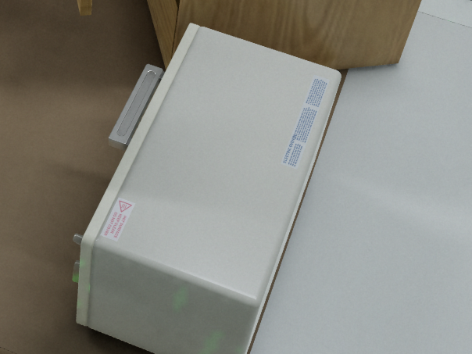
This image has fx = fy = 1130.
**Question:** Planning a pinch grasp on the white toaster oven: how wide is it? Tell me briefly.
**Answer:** 20 centimeters or so.

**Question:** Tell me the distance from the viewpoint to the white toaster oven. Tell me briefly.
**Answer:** Roughly 121 centimeters from the viewpoint.

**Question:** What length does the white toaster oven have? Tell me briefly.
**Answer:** Probably 40 centimeters.

